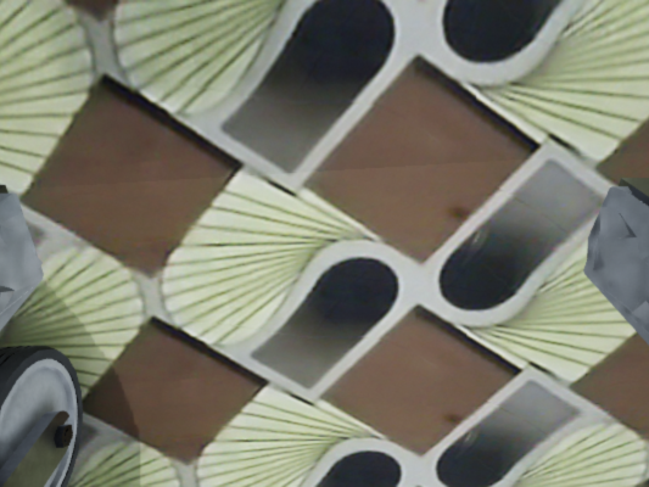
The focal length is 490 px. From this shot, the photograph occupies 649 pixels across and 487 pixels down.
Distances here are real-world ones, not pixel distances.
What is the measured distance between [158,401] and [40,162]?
28.4 cm

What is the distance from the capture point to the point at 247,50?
0.42 meters

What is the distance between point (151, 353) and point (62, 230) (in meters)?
0.16

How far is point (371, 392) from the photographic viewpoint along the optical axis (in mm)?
545

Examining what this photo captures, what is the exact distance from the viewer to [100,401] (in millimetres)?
541

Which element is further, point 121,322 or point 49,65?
point 121,322

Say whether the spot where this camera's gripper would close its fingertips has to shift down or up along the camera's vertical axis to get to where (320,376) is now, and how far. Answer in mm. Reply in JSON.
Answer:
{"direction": "down", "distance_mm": 149}

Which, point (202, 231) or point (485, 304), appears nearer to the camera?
point (202, 231)

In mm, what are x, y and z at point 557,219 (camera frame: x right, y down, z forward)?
(226, -23, 483)

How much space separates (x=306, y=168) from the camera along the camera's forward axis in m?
0.46

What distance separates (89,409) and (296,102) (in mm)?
414

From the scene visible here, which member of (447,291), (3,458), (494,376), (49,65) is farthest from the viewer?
(494,376)

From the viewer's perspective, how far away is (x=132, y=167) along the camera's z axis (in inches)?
17.92

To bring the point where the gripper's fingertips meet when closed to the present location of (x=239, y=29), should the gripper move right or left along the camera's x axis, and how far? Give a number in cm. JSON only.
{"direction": "left", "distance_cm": 7.2}

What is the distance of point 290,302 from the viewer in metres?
0.51

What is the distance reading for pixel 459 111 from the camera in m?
0.45

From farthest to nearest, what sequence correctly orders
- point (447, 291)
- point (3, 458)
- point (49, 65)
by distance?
1. point (447, 291)
2. point (49, 65)
3. point (3, 458)

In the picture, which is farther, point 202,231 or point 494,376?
point 494,376

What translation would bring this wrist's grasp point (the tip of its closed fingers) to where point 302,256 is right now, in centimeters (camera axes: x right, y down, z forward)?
(-2.0, 1.4, 41.5)

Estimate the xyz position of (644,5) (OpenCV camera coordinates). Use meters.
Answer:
(0.270, -0.201, 0.422)

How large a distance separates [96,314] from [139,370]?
78 mm

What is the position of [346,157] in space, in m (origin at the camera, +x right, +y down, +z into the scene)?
(0.020, -0.081, 0.458)

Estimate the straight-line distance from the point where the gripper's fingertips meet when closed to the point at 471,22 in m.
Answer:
0.42

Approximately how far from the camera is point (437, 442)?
0.57 m

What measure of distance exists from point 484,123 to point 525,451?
38.2 cm

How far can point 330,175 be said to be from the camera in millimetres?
463

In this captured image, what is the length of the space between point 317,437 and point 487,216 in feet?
1.03
